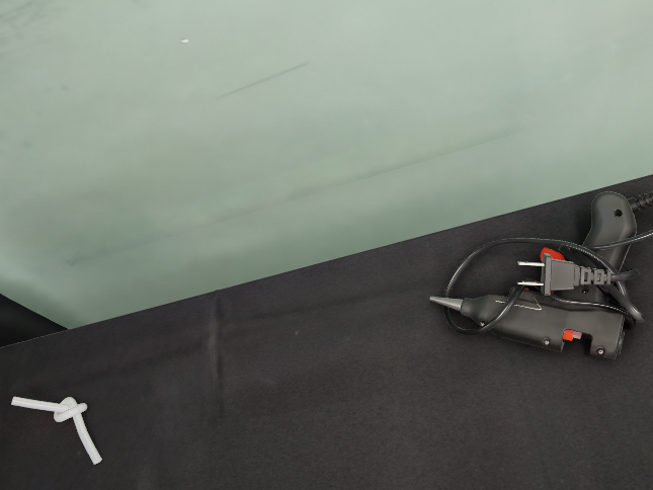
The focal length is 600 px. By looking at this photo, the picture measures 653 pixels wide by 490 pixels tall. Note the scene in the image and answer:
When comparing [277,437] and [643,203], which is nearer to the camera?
[643,203]

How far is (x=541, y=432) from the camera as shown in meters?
0.391

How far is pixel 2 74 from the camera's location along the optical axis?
65.7 cm

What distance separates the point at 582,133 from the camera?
34.59 inches

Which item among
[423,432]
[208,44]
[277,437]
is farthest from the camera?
[208,44]

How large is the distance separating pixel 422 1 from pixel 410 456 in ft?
1.555

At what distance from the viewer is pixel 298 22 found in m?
0.653

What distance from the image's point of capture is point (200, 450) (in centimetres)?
46.4

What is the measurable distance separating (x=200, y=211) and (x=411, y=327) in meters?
0.544

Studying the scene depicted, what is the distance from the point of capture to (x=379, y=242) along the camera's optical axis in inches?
41.96

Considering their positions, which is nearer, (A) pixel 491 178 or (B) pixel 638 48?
(B) pixel 638 48

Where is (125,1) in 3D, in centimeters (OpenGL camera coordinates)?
(-20.5, 24.7, -60.3)

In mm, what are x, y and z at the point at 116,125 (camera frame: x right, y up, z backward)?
(-263, 151, -745)

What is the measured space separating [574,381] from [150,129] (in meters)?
0.578

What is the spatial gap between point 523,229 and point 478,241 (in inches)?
1.36

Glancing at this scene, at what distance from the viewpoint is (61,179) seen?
817 millimetres

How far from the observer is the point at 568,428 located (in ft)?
1.270
